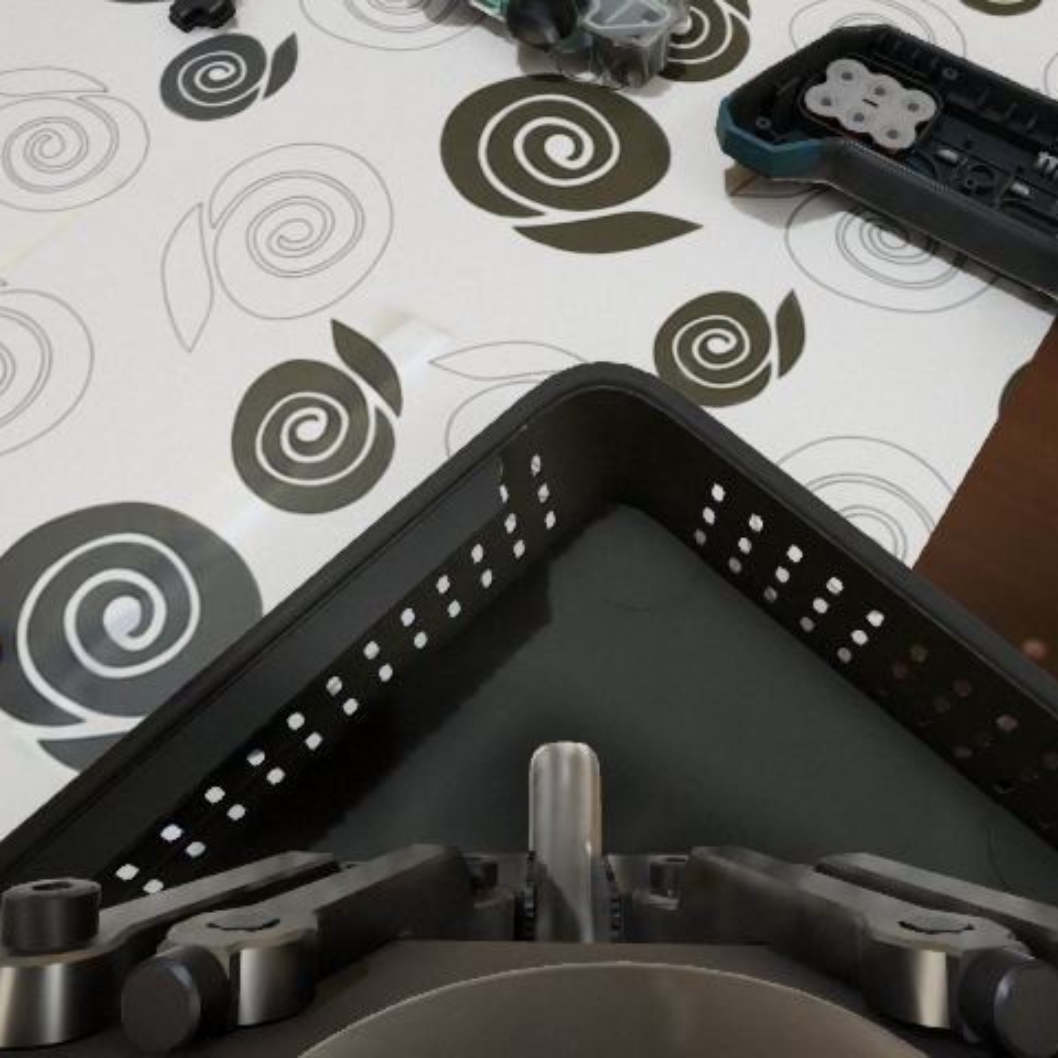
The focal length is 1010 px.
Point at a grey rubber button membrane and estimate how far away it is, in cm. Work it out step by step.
Pixel: (823, 100)
Endpoints: (824, 81), (914, 125)
Size in pixels = √((914 − 824)² + (125 − 81)²) = 100 px
Actual size ≈ 3.4 cm
Depth = focal length × actual size / size in pixels = 1010 × 3.4 / 100 = 34.3 cm
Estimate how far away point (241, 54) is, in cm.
36.6
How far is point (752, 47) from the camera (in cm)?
36.8
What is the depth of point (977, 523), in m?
0.288
